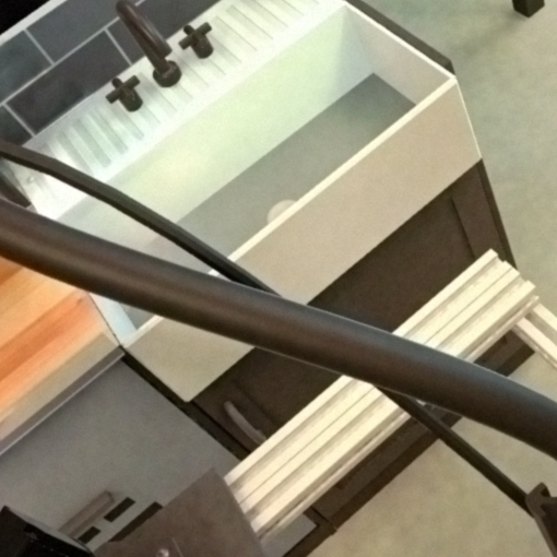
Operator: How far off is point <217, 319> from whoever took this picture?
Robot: 18.6 centimetres
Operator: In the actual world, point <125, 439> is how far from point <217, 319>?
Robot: 60.9 centimetres
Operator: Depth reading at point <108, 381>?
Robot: 71.5 centimetres
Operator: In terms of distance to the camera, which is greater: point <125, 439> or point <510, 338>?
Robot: Point <510, 338>
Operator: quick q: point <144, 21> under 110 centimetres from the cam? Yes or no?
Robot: Yes
